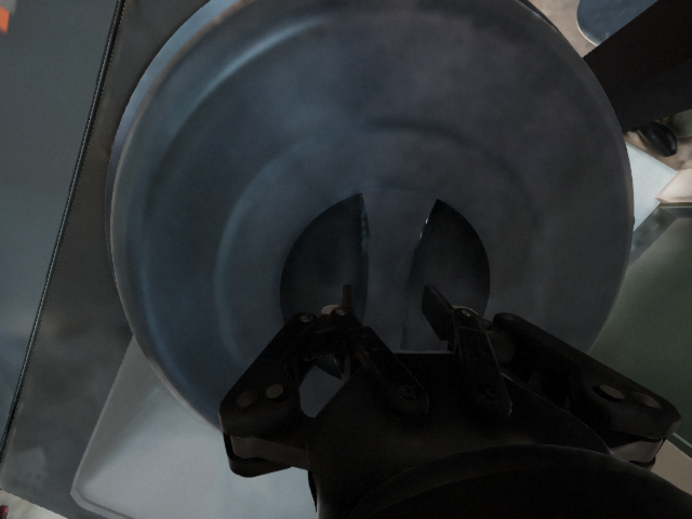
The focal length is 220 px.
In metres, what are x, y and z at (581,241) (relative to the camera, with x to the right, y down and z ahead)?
(0.156, -0.012, 0.148)

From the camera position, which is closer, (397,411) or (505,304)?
(397,411)

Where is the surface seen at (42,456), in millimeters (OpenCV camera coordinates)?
(-358, 233, 265)

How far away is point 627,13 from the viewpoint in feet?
2.990

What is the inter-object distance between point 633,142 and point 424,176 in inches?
61.82

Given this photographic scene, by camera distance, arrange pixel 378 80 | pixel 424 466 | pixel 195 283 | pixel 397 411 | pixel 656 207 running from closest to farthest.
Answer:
pixel 424 466 < pixel 397 411 < pixel 378 80 < pixel 195 283 < pixel 656 207

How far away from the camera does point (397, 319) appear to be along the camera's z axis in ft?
0.531

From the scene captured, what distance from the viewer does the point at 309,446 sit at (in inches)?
2.40

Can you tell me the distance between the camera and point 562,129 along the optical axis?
129mm

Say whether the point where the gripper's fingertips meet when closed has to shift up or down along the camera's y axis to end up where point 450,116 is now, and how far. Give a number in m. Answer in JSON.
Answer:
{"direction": "up", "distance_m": 0.107}

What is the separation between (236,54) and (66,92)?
0.170 metres

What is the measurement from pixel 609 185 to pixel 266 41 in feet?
0.697

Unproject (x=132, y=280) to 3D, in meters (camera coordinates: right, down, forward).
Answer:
(-0.133, 0.013, 0.140)

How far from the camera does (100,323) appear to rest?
22.3cm

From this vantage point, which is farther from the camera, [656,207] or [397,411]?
[656,207]

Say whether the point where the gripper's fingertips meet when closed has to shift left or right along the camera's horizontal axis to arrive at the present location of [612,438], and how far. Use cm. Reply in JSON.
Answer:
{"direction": "right", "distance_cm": 5.0}

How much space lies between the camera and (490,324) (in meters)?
0.118

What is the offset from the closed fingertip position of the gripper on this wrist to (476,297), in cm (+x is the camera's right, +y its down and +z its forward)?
(6.8, 0.3, 0.1)

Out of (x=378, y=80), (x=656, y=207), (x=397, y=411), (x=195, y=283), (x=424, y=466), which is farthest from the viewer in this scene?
(x=656, y=207)

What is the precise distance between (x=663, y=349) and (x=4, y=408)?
1.673m

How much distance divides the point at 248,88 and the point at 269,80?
1.2 cm

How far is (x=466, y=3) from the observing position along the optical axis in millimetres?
112

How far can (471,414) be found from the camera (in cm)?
6.7

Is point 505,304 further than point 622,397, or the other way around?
point 505,304

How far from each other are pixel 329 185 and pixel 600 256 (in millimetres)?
187

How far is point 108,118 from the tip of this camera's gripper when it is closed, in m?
0.258

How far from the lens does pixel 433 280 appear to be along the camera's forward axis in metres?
0.180
